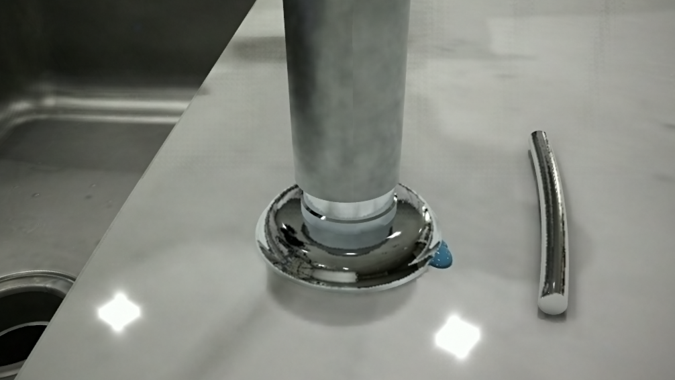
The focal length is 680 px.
> How far is point (100, 128) to the metal spout located at (554, 293)? Tell me briefly.
About 69.5 centimeters, straight-line.
> How far is point (322, 308) to point (600, 150)? Tell me briefly.
About 12.4 centimeters, straight-line.
> How far is point (66, 283) to point (317, 130)? Tell me briefly.
About 46.3 centimeters, straight-line.
> How far is point (635, 9) to point (504, 66)? Tell me briefly.
About 11.9 centimeters, straight-line.
> Say which is nearer to the lens: the metal spout located at (554, 293) or point (600, 150). Answer in a sentence.
I'd say the metal spout located at (554, 293).
> Camera-to-point (66, 283) range? Tell me briefly.
56.2 centimeters, roughly.
